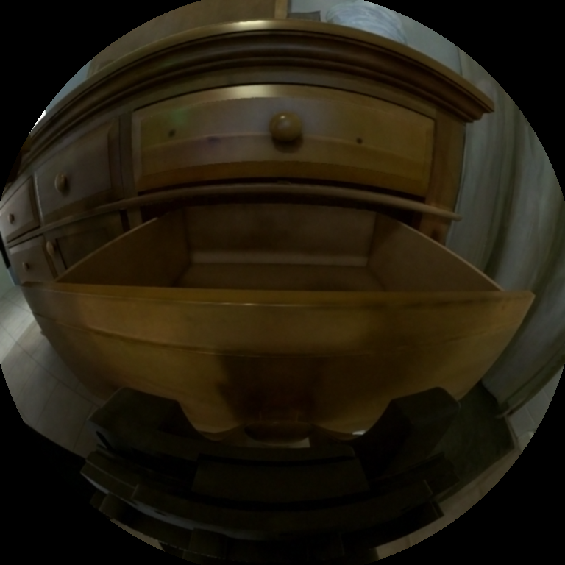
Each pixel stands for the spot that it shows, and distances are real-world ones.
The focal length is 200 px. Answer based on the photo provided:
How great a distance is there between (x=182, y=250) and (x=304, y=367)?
1.466ft

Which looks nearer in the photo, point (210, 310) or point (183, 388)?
point (210, 310)

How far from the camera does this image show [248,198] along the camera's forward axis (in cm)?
68.8

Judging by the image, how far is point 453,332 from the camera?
91 millimetres

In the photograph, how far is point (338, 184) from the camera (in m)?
0.659

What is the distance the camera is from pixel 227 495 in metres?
0.018

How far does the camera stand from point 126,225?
1.032 ft

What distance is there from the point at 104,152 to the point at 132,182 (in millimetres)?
100

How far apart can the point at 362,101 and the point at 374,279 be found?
0.372 meters

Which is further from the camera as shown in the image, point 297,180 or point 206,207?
point 297,180

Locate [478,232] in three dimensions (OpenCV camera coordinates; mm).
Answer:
(865, -222, 575)

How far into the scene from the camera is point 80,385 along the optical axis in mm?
451

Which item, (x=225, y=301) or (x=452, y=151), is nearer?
(x=225, y=301)

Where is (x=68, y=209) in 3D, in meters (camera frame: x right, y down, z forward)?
(-0.501, -0.172, 0.260)

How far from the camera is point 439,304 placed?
84 mm

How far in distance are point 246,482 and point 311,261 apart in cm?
48.9

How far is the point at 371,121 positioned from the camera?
0.219m

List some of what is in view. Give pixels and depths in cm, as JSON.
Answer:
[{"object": "drawer", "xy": [369, 142], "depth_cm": 23.8}]
